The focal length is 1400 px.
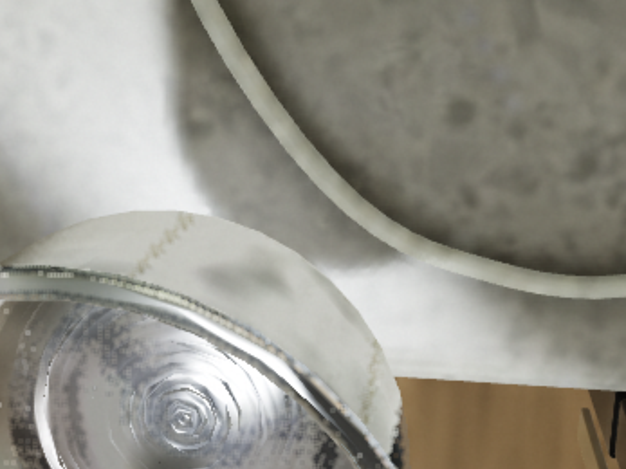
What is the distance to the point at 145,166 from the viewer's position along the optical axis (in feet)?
1.26

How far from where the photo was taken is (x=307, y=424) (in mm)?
270

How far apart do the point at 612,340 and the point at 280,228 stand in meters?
0.10

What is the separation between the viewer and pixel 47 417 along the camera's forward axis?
27.6 cm

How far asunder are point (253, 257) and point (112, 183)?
0.17 m

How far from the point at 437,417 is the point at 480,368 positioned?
0.99 m

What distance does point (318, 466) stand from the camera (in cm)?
27.2

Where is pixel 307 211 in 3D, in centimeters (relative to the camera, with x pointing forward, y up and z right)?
(38.5, 0.6, -0.1)

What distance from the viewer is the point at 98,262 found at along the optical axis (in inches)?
8.03

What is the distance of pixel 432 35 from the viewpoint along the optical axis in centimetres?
36.9

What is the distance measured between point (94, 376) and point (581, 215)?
160 millimetres

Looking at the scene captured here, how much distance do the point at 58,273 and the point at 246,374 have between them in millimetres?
92

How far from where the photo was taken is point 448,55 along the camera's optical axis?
1.215 feet

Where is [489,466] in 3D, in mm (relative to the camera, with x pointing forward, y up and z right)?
(1382, -229, 175)

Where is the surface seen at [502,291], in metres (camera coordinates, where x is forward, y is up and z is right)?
(0.386, -0.016, 0.052)

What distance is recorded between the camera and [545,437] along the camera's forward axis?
4.493 feet

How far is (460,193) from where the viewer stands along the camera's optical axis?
38.0 centimetres
